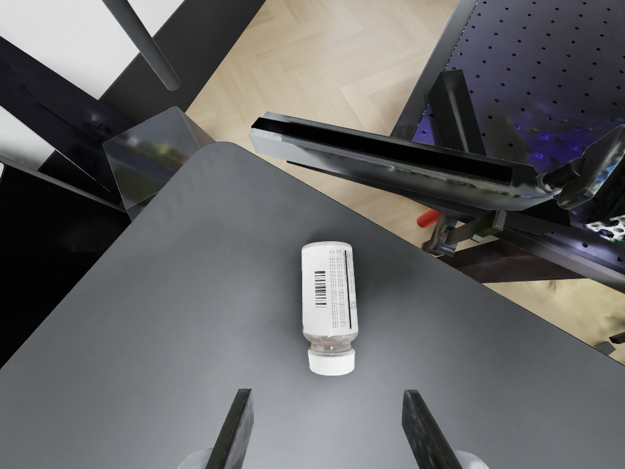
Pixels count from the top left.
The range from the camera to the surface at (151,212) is 10 inches.
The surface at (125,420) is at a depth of 8 inches.
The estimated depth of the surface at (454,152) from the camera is 7 inches.
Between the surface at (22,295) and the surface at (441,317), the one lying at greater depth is the surface at (22,295).
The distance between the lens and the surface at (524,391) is 8 inches.
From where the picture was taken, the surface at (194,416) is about 8 inches away.
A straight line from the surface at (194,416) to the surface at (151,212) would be 9 inches long.
